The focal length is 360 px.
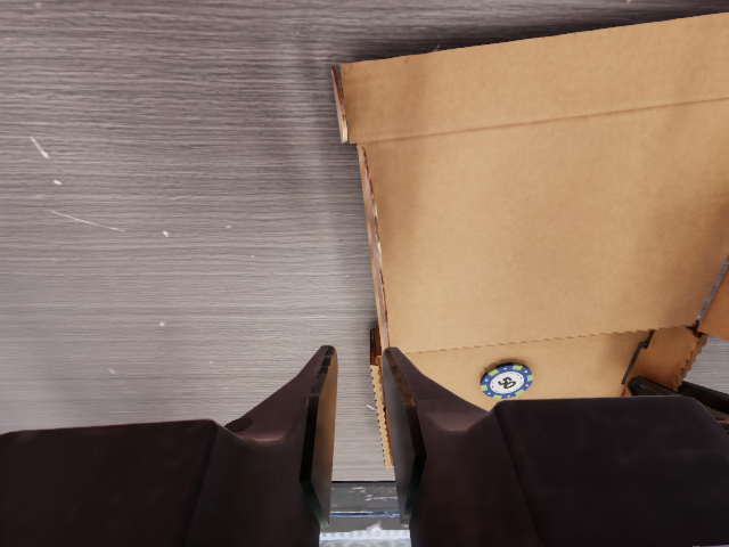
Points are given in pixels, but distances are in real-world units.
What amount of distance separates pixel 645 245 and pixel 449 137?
0.121 m

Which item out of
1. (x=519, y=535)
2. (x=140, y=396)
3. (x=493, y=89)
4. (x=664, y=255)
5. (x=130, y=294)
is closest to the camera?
(x=519, y=535)

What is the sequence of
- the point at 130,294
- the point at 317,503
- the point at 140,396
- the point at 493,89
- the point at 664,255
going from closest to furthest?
the point at 317,503 < the point at 493,89 < the point at 664,255 < the point at 130,294 < the point at 140,396

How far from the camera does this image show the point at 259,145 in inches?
7.00

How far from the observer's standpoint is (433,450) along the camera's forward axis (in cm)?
6.7

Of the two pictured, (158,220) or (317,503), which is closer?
(317,503)

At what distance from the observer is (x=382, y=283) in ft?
0.505

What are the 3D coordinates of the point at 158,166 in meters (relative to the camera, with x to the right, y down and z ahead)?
(-0.106, -0.055, 0.183)

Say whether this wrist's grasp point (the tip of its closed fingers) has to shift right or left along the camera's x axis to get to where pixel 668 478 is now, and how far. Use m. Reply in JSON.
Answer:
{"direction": "right", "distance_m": 0.029}

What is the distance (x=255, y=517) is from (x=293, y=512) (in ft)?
0.092

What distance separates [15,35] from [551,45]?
8.72 inches

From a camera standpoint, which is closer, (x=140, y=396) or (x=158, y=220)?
(x=158, y=220)

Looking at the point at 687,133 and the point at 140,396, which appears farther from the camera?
the point at 140,396

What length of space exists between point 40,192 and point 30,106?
0.045 m

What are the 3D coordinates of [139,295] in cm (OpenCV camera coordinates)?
(-14.5, 1.4, 22.9)

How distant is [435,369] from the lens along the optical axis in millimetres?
274

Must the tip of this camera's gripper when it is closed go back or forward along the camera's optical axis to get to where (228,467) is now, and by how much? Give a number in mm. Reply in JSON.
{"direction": "back", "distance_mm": 105}

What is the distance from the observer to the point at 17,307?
23.1 cm

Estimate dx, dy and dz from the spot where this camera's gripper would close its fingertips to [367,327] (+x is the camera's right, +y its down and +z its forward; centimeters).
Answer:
(0.5, 1.1, 10.7)

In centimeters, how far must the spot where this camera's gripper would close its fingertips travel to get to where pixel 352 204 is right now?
8.5

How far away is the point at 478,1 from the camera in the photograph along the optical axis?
5.82 inches

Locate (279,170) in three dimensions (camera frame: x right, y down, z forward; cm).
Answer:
(-4.4, -5.4, 18.5)

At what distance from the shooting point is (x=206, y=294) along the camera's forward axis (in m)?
0.229

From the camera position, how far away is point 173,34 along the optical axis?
15.1 cm

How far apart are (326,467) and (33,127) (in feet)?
0.675

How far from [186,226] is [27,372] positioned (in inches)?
7.55

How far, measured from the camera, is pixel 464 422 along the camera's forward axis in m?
0.067
